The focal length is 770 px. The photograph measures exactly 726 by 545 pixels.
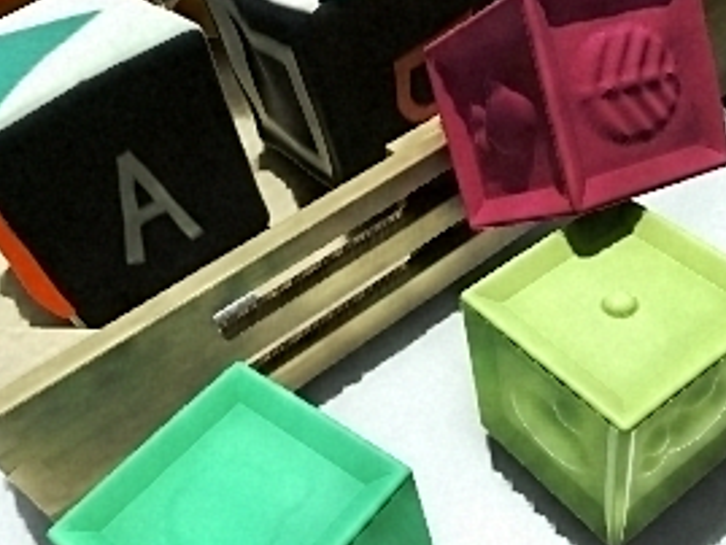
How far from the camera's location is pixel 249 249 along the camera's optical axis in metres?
0.21

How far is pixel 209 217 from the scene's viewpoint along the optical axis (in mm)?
268

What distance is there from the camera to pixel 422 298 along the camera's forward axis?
0.844 feet

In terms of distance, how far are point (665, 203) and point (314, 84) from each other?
12.9cm

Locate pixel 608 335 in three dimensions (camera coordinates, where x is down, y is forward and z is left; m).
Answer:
(0.014, 0.168, -0.055)

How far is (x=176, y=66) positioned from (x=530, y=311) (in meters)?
0.13

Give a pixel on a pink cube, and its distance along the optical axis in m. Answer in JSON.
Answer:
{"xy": [627, 60], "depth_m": 0.190}

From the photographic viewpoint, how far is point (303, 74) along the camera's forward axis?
0.26 metres

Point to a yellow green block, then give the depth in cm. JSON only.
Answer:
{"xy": [622, 303], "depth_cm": 17.1}

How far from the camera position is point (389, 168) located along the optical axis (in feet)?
0.74

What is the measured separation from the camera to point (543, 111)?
188 mm

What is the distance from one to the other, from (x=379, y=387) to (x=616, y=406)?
0.319 feet

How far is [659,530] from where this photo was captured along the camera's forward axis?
184 mm

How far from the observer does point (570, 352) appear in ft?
0.55

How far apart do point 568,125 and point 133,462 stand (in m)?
0.12

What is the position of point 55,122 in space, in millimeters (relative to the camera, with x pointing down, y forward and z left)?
(-40, 225, 84)

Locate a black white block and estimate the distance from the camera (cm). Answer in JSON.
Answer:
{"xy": [74, 79], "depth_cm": 22.7}
